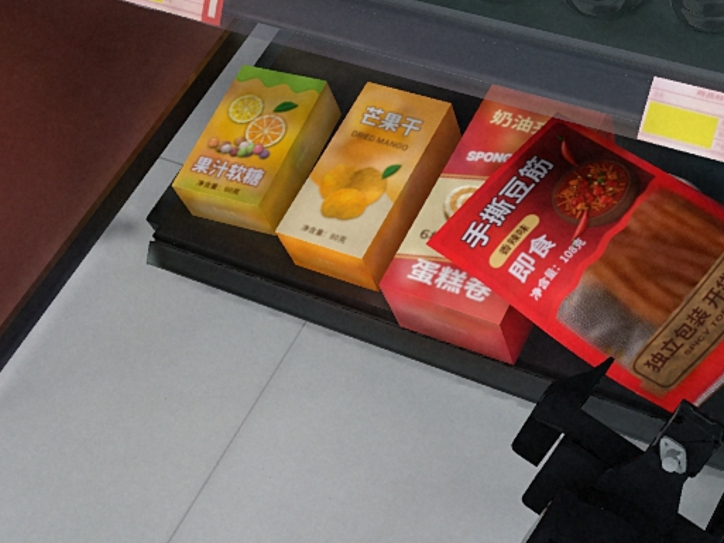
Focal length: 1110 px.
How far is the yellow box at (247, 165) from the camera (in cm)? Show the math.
Real size ≈ 16.4 cm
Endpoints: (217, 221), (297, 76)
Apparent size = √((297 − 217)² + (221 − 76)²) = 166 px
Depth = focal length × real size / apparent size = 1110 × 16.4 / 166 = 109.7 cm
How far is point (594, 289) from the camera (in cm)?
82.4
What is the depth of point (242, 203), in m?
1.032
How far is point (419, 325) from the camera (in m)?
0.971
